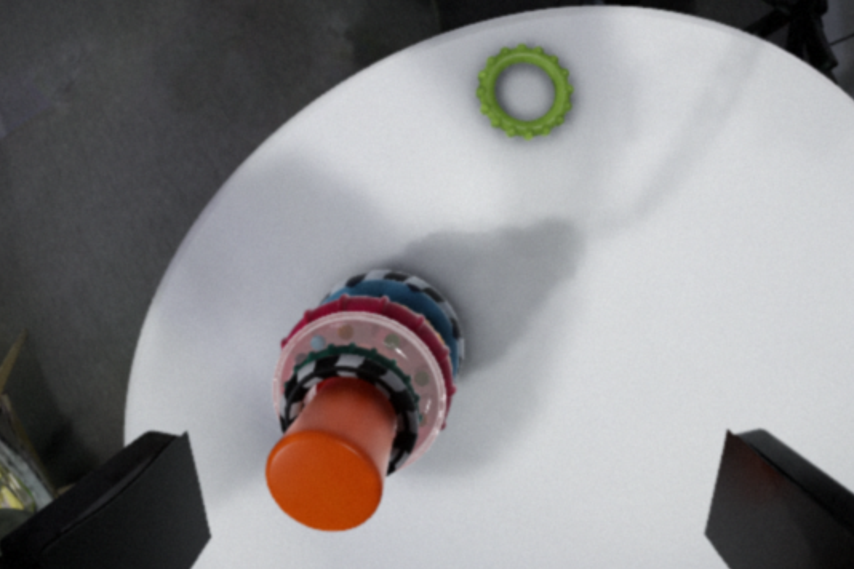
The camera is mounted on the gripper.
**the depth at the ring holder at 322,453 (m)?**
Somewhere near 0.14 meters.

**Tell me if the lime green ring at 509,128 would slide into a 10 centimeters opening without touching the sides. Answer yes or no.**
Yes.

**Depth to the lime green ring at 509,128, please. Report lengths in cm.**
32 centimeters.

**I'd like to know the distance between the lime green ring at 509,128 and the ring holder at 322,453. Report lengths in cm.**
Roughly 24 centimeters in a straight line.

